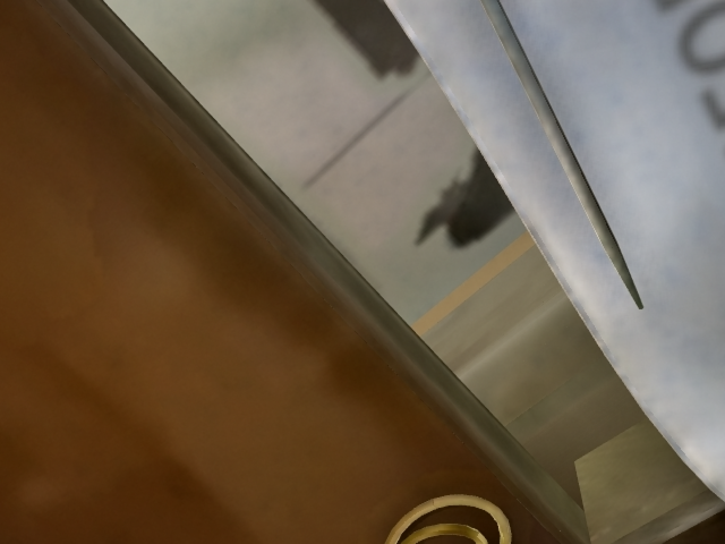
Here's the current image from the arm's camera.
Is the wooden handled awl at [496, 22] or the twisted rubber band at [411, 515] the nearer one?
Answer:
the wooden handled awl
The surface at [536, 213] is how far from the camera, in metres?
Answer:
0.118 m
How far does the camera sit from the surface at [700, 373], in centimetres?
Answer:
12.4 cm
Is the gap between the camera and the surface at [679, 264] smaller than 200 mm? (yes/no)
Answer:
yes
